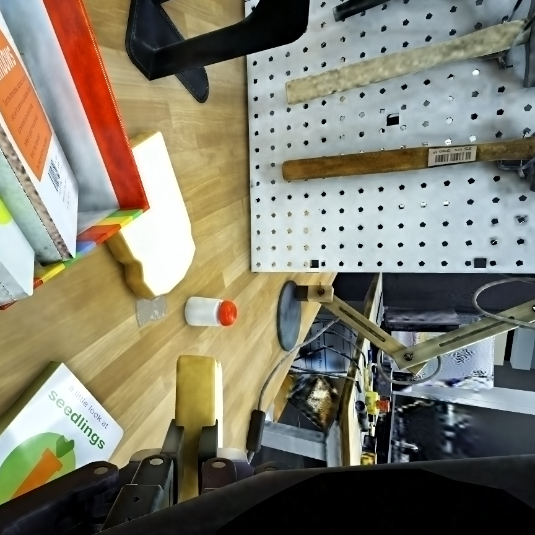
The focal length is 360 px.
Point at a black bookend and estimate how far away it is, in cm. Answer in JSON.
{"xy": [152, 49], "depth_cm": 36.1}
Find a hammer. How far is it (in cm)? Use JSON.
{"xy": [296, 173], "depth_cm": 50.7}
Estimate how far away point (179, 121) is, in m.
0.41
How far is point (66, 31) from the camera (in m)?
0.18
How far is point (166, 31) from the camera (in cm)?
38.0
